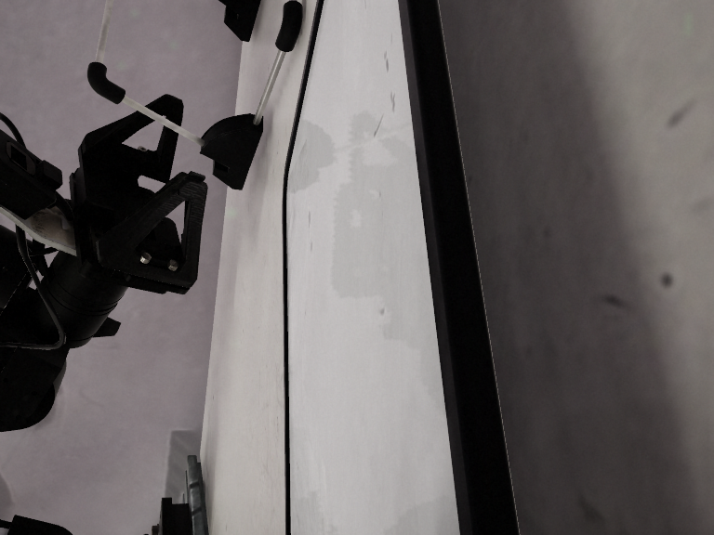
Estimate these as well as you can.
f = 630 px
pixel (495, 64) depth (from camera) - 0.143 m.
the easel at (233, 139) distance to camera - 0.433 m.
depth to pixel (570, 390) - 0.109 m.
pixel (130, 340)–the easel at (233, 139) distance - 0.373 m.
distance from camera to pixel (214, 32) - 0.662 m.
further back: pixel (274, 392) or pixel (252, 249) - Pixel (252, 249).
